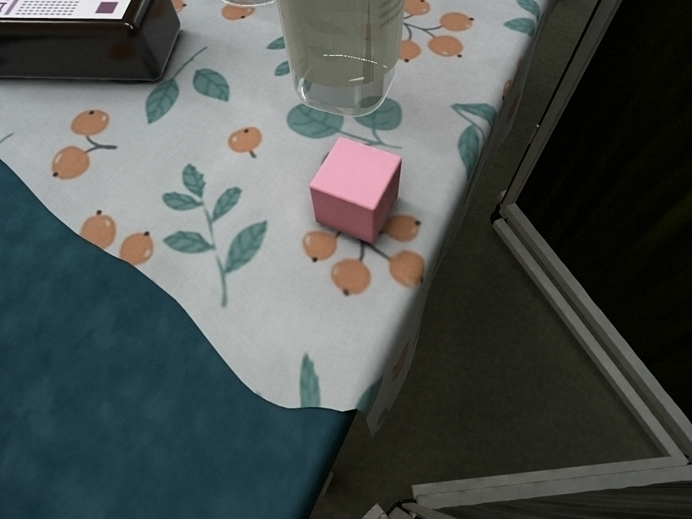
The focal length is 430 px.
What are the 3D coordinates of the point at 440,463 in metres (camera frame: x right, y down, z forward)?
(0.180, 0.387, 0.820)

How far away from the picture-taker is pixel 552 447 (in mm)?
825

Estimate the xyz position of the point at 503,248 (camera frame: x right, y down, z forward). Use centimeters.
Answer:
(37.4, -2.6, 102.7)

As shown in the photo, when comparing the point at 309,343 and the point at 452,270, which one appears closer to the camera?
the point at 309,343

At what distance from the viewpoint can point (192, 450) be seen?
181 millimetres

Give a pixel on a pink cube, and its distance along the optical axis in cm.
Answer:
[348,171], 20.2 cm

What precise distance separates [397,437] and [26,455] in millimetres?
750

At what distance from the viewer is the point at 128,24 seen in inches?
9.82

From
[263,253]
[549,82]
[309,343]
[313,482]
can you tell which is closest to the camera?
[313,482]

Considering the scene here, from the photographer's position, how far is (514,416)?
85.3cm

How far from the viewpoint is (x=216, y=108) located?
27.1 centimetres

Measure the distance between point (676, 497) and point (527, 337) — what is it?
475mm

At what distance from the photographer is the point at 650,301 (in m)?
0.711

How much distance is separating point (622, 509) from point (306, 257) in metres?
0.422

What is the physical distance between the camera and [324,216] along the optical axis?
21.7 centimetres

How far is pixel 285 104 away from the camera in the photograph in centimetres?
27.0

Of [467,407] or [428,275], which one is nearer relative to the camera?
[428,275]

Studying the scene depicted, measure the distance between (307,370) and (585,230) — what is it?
74.7 centimetres
